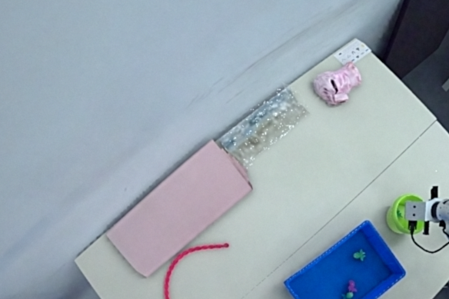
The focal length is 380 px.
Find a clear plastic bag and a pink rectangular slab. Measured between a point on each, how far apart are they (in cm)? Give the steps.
Clear plastic bag: pixel (283, 117), depth ≈ 114.6 cm
Pink rectangular slab: pixel (211, 177), depth ≈ 105.9 cm
Gap in the image plane ≈ 27.9 cm
Depth gap = 114.6 − 105.9 = 8.7 cm
Distance = √(gap in the image plane² + depth gap²) = √(27.9² + 8.7²) = 29.2 cm
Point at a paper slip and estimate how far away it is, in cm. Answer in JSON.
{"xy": [354, 54], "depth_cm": 123.4}
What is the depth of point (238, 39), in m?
0.77
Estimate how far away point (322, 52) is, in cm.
119.0
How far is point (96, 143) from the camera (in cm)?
69.7
